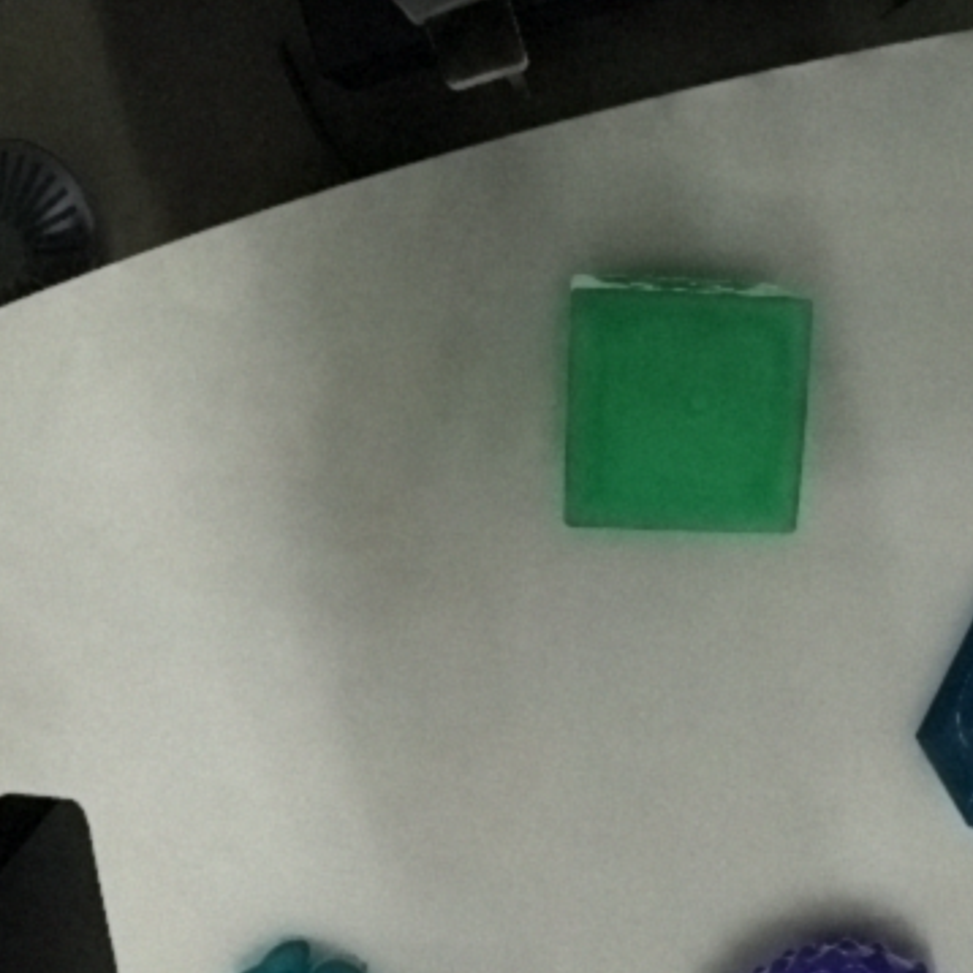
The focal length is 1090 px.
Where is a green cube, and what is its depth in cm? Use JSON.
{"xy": [721, 392], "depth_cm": 24.2}
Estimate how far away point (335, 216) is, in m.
0.286
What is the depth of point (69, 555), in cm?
31.2
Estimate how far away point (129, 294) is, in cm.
29.3
